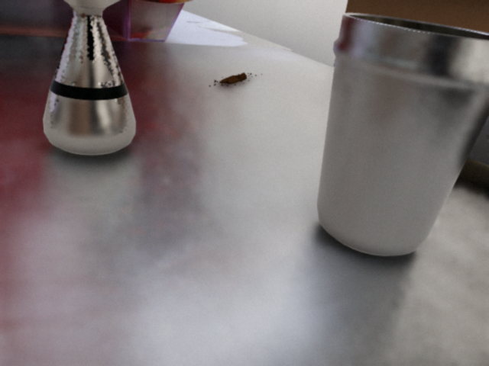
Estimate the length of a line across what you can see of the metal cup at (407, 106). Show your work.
Actual size ≈ 9.0 cm
Edge pixels: (392, 256), (417, 20)
Size in the image = √((417 − 392)² + (256 − 20)²) = 237 px
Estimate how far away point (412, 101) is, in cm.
12.6
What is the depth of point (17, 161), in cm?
19.0
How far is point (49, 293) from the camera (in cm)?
12.1
